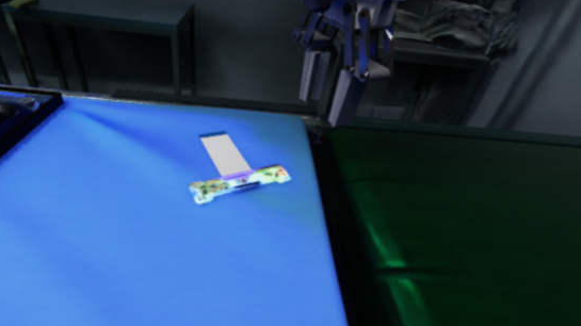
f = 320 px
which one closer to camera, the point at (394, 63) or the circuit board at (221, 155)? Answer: The circuit board at (221, 155)
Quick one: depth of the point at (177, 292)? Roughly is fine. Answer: 0.25 m
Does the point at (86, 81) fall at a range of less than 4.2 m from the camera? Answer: Yes
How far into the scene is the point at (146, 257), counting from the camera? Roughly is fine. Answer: 0.27 m
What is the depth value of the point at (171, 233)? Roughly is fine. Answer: 0.29 m
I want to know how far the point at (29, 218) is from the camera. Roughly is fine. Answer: 0.28 m
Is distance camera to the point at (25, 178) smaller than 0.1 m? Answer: No
